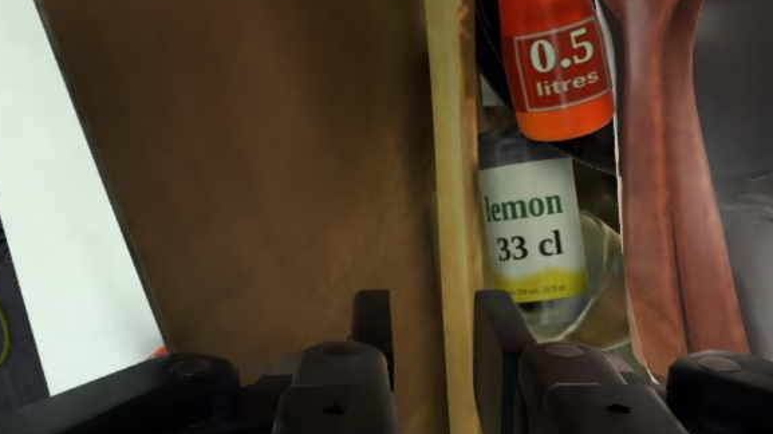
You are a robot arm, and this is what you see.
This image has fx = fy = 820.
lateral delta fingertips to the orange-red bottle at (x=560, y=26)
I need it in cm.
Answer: 3.3 centimeters right
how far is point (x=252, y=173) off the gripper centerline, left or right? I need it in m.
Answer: 0.035 meters left
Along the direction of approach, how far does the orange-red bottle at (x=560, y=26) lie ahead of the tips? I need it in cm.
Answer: ~5.5 centimeters
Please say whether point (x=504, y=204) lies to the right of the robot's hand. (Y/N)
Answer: Y
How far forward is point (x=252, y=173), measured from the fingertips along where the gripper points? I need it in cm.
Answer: ~0.8 centimeters
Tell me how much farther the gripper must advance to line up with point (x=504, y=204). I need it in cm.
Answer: ~8.7 centimeters
